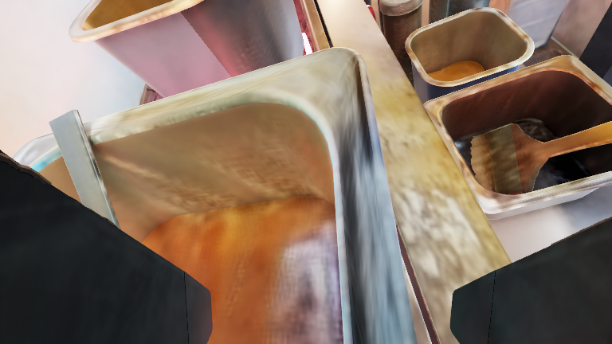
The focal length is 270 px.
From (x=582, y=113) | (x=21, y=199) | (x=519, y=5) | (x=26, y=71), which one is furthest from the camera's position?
(x=519, y=5)

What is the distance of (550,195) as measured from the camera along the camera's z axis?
0.251 metres

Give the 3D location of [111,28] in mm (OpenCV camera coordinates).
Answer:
(-103, -76, 144)

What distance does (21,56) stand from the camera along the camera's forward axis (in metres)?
0.285

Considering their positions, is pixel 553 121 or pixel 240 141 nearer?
pixel 240 141

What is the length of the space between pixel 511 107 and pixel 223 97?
40.8cm

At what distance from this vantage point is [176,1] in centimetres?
13.0

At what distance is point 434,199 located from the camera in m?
0.191

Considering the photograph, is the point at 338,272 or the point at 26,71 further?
the point at 26,71

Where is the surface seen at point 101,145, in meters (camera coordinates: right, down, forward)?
(-0.080, -0.010, 0.106)

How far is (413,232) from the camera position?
0.175 metres

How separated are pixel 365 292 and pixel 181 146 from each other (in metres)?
0.089

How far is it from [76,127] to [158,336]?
0.093 metres

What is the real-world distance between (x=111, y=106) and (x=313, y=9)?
0.985 ft

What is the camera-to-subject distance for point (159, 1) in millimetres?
231

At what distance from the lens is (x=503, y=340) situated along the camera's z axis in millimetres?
54

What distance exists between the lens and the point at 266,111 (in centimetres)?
8.8
